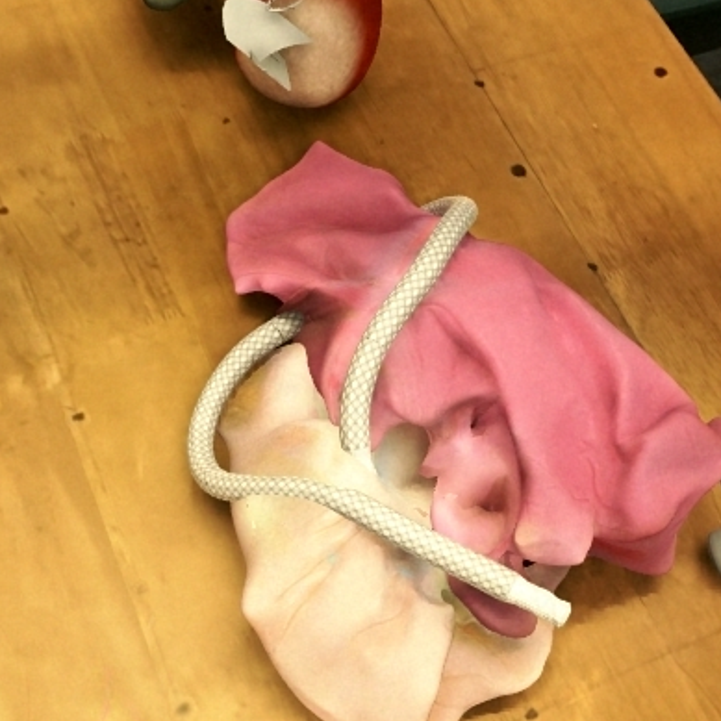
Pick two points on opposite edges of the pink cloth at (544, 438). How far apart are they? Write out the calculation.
Physical size ≈ 14.5 cm
Opposite edges: (398, 333), (676, 533)
Apparent size = sqrt((676 - 398)^2 + (533 - 333)^2) = 342 px
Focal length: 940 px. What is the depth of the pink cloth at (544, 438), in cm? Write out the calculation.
Distance from the camera = focal length * physical size / apparent size = 940 * 14.5 / 342 = 39.9 cm
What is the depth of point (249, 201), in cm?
53.0
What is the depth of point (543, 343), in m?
0.401
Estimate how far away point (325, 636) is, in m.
0.397
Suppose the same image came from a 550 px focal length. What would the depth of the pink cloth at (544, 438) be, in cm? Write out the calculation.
Distance from the camera = focal length * physical size / apparent size = 550 * 14.5 / 342 = 23.3 cm
